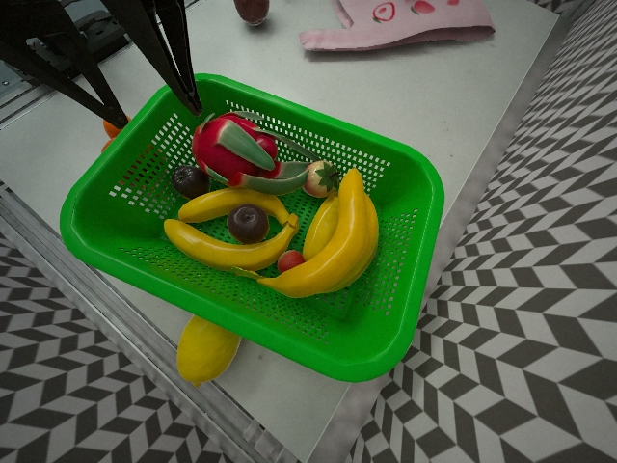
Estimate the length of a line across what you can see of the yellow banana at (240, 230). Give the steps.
True size: about 15.8 cm
Opposite edges: (178, 214), (288, 243)
Size in pixels = sqrt((288 - 178)^2 + (243 - 214)^2) = 114 px
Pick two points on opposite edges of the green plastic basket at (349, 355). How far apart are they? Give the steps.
True size: about 36.8 cm
Opposite edges: (112, 141), (425, 288)
Size in pixels = sqrt((425 - 112)^2 + (288 - 141)^2) = 346 px
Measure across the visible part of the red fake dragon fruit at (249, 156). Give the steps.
True size: about 14.1 cm
Opposite edges: (202, 123), (296, 190)
Size in pixels = sqrt((296 - 202)^2 + (190 - 123)^2) = 115 px
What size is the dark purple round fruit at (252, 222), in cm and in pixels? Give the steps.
True size: about 5.0 cm
Opposite edges: (227, 227), (267, 220)
Size in pixels = sqrt((267 - 227)^2 + (227 - 220)^2) = 41 px
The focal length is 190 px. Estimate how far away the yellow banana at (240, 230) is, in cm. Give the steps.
Depth = focal length * true size / size in pixels = 190 * 15.8 / 114 = 26.3 cm
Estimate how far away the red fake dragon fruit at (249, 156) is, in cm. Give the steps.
Depth = focal length * true size / size in pixels = 190 * 14.1 / 115 = 23.3 cm
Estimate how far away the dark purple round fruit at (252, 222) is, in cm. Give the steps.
Depth = focal length * true size / size in pixels = 190 * 5.0 / 41 = 23.2 cm
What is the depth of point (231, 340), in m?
0.210
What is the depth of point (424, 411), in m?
0.188
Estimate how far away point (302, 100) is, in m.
0.371
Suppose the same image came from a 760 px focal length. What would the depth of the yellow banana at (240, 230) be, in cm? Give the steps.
Depth = focal length * true size / size in pixels = 760 * 15.8 / 114 = 105.3 cm
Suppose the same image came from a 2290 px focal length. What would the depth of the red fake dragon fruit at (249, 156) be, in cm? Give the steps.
Depth = focal length * true size / size in pixels = 2290 * 14.1 / 115 = 280.8 cm
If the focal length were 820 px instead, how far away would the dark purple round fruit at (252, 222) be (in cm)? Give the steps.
Depth = focal length * true size / size in pixels = 820 * 5.0 / 41 = 100.0 cm
